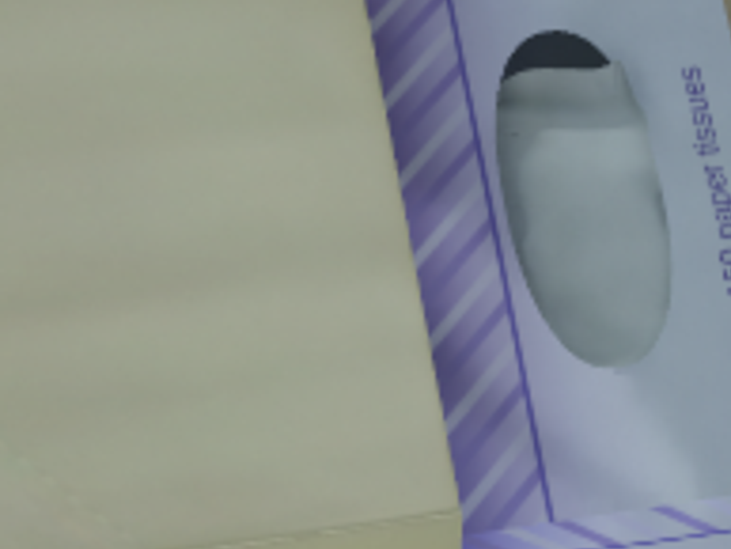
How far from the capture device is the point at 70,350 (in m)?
1.109

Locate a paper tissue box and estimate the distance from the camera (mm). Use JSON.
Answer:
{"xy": [577, 229], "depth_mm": 1177}

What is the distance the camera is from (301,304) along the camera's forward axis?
1116 millimetres

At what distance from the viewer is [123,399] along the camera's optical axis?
1.100 meters

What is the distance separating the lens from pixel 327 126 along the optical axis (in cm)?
114.8

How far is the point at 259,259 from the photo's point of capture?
1124mm

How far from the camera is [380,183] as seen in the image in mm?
1137

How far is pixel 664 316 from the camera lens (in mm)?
1161

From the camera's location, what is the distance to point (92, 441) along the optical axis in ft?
3.587

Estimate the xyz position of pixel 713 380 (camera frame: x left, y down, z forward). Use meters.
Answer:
(-0.099, 0.030, 1.146)
